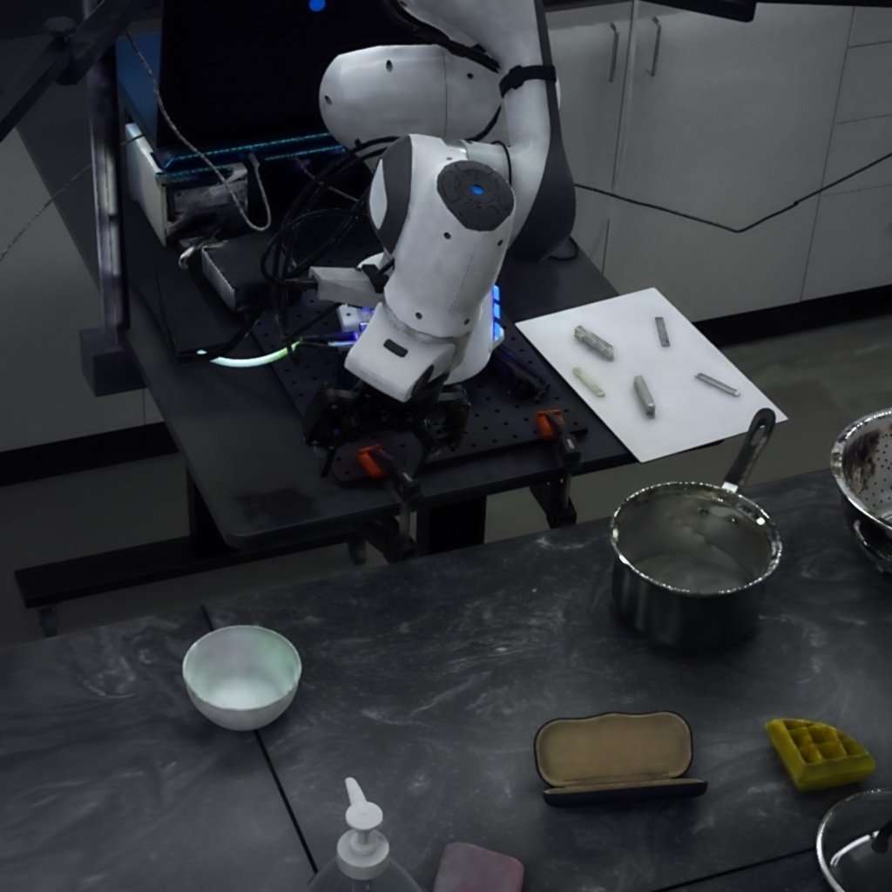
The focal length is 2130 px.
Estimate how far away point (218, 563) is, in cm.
373.5
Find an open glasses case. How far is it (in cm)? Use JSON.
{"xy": [625, 769], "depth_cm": 205.9}
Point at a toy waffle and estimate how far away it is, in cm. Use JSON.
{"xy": [844, 760], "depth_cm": 204.0}
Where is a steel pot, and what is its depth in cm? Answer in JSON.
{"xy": [700, 604], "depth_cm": 214.5}
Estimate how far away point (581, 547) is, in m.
2.33
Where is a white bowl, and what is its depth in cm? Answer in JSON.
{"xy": [245, 696], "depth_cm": 211.6}
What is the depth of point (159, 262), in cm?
266.5
